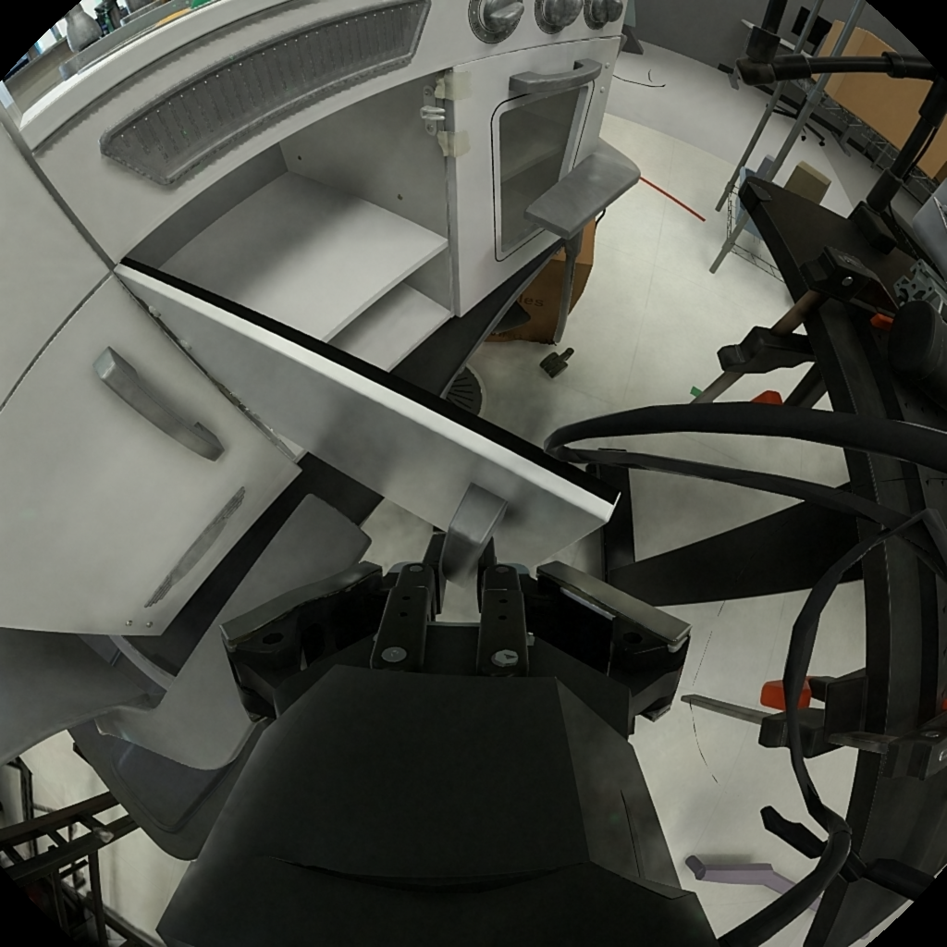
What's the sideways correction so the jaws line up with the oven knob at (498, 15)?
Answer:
2.2 cm to the right.
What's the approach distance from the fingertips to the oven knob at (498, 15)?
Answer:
Roughly 3.7 cm.
